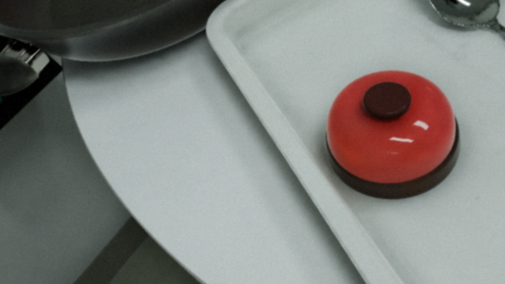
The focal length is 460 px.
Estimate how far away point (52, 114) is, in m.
0.802
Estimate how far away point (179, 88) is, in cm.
34.0
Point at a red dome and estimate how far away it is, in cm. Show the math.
Pixel: (382, 133)
Endpoints: (325, 134), (460, 134)
Size in the image = 460 - 325 = 135 px
Actual size ≈ 6.8 cm
Depth = focal length × actual size / size in the image = 460 × 6.8 / 135 = 23.2 cm
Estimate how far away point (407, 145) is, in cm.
21.6
